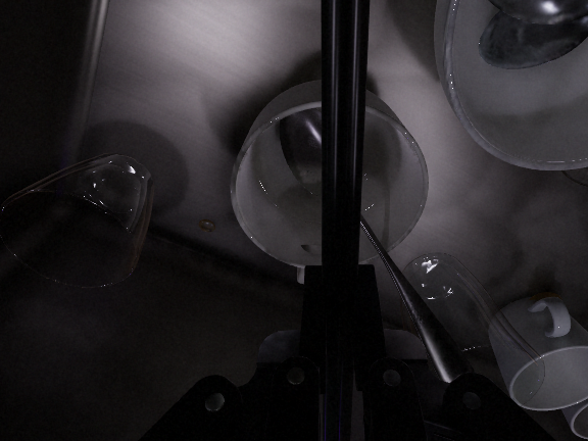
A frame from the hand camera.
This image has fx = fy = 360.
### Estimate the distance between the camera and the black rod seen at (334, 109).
Maybe 0.079 metres.

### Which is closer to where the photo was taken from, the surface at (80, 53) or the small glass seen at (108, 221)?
The surface at (80, 53) is nearer.

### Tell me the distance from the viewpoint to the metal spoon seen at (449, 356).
The metal spoon seen at (449, 356) sits about 0.206 metres away.

